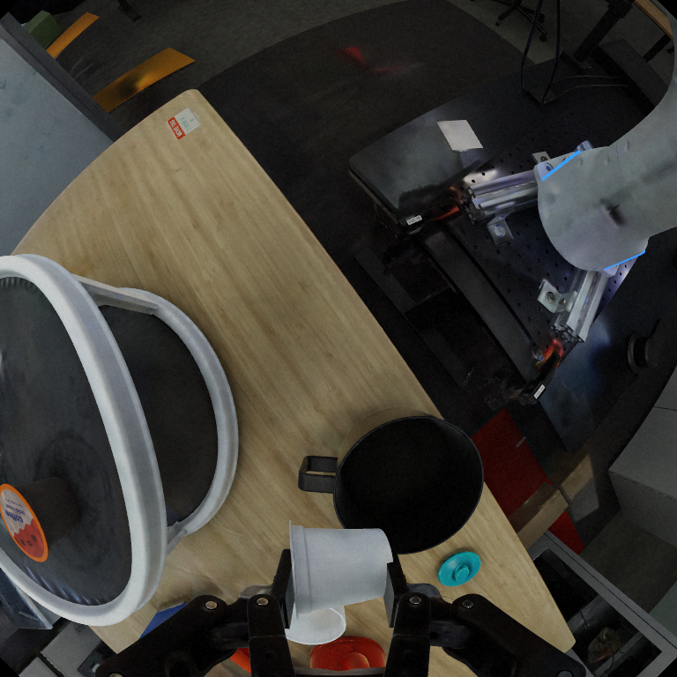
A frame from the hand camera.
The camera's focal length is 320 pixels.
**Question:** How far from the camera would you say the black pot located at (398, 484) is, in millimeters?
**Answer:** Approximately 312 mm

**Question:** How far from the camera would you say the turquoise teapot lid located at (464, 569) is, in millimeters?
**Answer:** Approximately 291 mm

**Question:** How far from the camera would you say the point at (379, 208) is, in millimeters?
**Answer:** Approximately 1164 mm

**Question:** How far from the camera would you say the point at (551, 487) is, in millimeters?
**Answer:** Approximately 1053 mm

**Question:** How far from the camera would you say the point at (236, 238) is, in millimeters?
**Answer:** Approximately 326 mm

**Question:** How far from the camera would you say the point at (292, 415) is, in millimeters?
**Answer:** Approximately 319 mm

